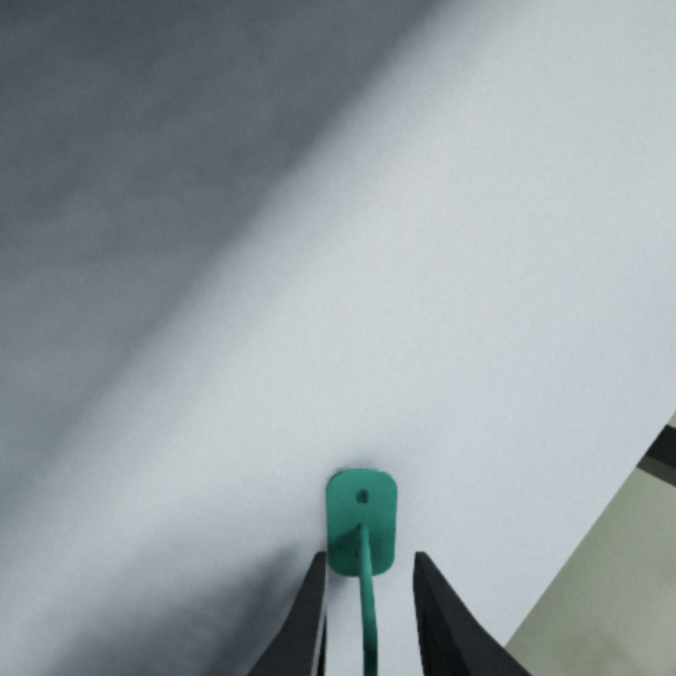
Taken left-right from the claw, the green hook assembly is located 0.5 cm to the left.
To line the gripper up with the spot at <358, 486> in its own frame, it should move 0.4 cm to the left and 1.7 cm up.
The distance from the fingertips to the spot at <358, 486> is 2.3 cm.
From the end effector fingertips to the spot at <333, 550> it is 2.1 cm.
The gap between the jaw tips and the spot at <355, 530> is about 1.6 cm.
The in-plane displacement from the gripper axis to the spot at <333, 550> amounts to 1.1 cm to the left and 1.0 cm down.
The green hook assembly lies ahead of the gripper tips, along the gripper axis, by 1.5 cm.
